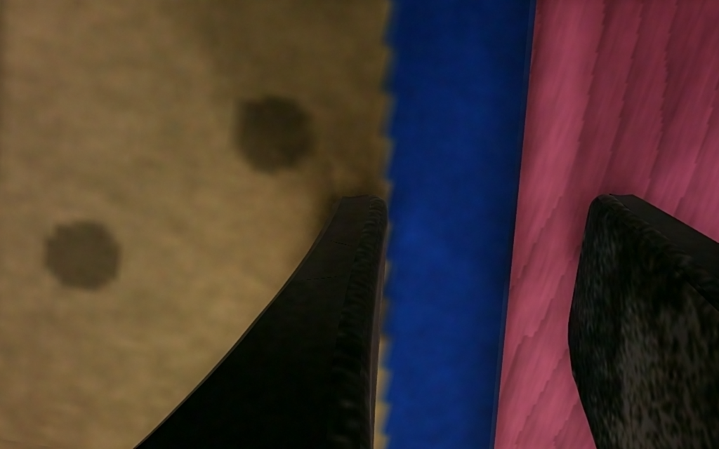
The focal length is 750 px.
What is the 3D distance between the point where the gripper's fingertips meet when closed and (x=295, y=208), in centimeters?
2.1

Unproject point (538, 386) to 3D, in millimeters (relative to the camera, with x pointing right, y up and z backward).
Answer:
(23, -21, -98)

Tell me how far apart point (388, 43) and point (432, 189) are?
17mm

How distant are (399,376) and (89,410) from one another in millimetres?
38

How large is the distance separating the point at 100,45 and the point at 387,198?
34 millimetres

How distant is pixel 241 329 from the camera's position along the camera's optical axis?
0.286ft

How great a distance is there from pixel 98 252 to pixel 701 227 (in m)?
0.071

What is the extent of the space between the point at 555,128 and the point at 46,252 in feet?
0.192

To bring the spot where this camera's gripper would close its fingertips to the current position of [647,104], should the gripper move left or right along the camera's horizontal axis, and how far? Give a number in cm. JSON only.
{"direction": "right", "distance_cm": 1.9}

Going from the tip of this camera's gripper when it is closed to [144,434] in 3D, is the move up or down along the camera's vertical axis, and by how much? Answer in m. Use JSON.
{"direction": "down", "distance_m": 0.023}

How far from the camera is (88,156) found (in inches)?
3.11

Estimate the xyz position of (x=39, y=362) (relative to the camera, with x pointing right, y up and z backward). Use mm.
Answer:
(-38, -16, -88)

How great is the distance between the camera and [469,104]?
0.079 m

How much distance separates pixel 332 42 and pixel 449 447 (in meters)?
0.052

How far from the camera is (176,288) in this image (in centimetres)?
8.5

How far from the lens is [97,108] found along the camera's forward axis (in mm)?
77

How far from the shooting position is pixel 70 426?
9.1cm

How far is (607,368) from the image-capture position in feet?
0.235

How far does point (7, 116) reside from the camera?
0.077 metres

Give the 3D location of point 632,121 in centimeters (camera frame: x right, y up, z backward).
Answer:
(3.1, 1.2, -8.5)

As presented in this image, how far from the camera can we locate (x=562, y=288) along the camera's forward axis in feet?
0.303

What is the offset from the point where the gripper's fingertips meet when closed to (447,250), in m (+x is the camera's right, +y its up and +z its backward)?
(-0.003, 0.000, -0.003)
